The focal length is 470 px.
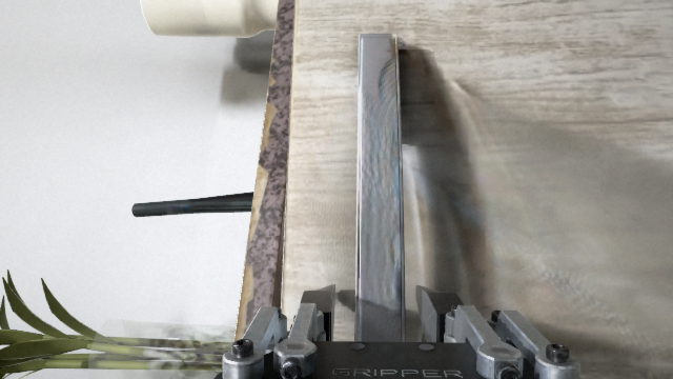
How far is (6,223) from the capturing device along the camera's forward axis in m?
0.71

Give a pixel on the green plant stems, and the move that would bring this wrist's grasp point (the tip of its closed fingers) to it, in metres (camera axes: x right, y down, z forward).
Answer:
(34,350), offset (-0.337, 0.119, 0.259)

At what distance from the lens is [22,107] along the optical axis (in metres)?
0.78

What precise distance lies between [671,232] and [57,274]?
28.83 inches

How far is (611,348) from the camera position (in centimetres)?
22.0

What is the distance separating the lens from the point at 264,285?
0.765 feet

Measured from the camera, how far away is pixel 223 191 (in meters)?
0.72

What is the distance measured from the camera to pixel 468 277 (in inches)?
9.15

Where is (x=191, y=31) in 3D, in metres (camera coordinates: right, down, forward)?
(-0.209, -0.229, 0.675)

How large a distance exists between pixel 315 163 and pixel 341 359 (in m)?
0.14

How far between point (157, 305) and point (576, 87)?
59.6cm

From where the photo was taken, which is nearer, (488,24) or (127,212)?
(488,24)

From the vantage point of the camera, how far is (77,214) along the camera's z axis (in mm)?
711

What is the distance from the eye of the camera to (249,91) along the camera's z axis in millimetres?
782

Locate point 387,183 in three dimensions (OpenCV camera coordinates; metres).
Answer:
(0.024, -0.003, 0.223)

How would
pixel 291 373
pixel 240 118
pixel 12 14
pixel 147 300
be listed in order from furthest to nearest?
pixel 12 14 > pixel 240 118 > pixel 147 300 > pixel 291 373

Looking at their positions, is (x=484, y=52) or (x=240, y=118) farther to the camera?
(x=240, y=118)

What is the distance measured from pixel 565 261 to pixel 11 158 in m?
0.82
